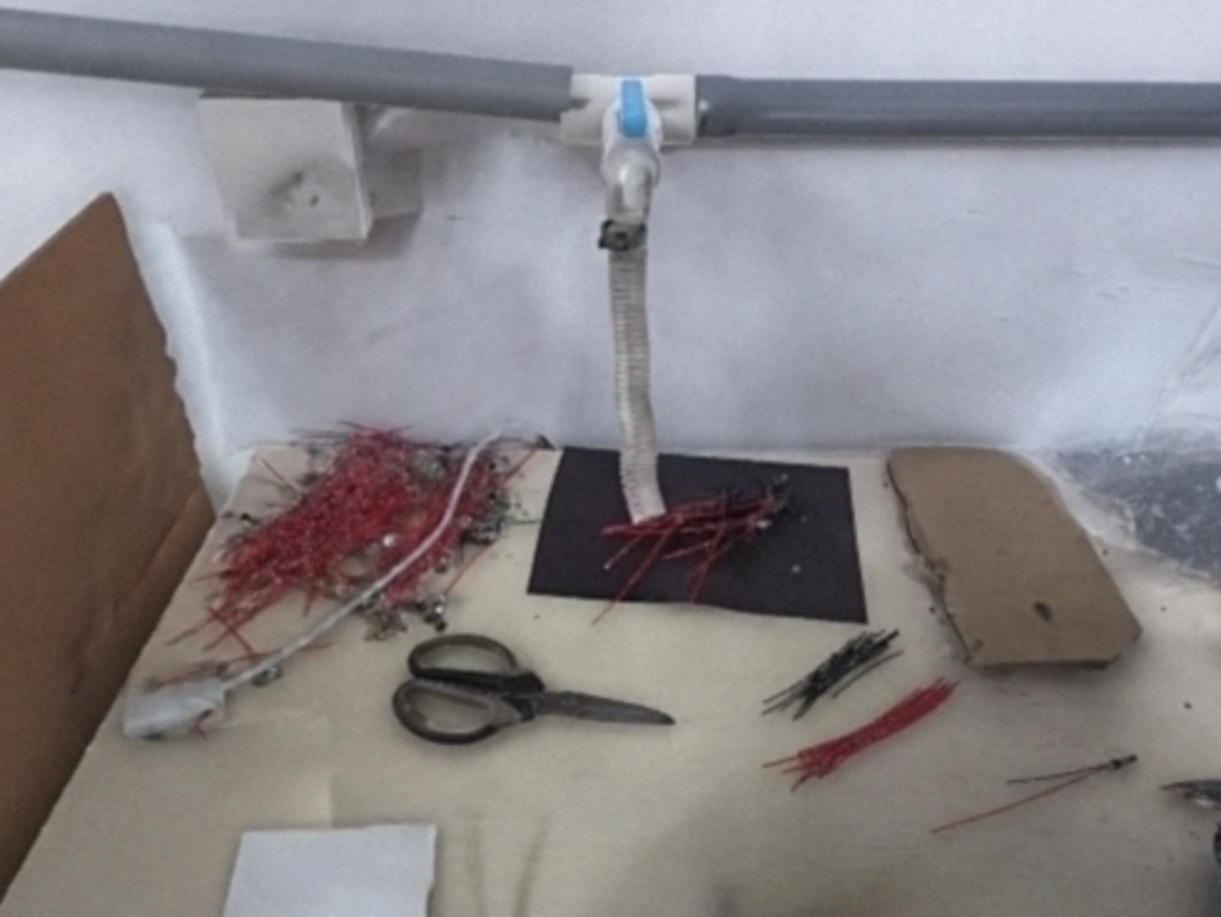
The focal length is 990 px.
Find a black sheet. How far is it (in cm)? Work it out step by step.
Location: (791, 584)
Endpoints: (545, 520), (856, 545)
Span in the image = sqrt((856 - 545)^2 + (545 - 520)^2) = 312 px
Actual span ≈ 20.5 cm
Depth = focal length * actual span / span in the image = 990 * 20.5 / 312 = 65.0 cm
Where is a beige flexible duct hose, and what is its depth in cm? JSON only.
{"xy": [634, 474], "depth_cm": 51.3}
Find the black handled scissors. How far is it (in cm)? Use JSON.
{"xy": [536, 703], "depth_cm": 53.3}
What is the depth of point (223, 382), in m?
0.688
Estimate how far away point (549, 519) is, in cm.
65.7
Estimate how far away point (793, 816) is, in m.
0.490
